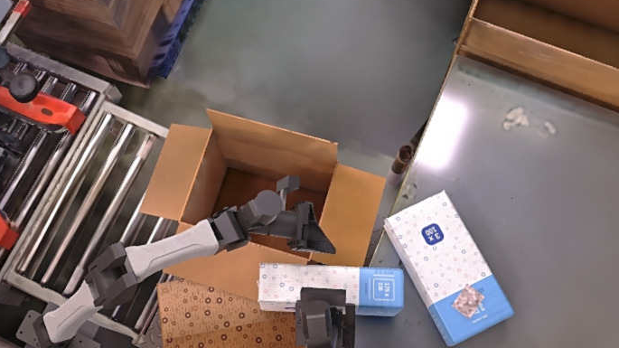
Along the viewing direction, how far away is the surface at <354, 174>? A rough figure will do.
Around 6 feet.

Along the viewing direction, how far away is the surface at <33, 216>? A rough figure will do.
Around 7 feet.

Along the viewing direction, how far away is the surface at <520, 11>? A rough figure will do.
Around 8 feet.

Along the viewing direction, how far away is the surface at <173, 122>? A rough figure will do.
Around 9 feet.

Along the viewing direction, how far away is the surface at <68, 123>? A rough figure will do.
Around 7 feet.

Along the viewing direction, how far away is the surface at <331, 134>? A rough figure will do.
Around 9 feet.

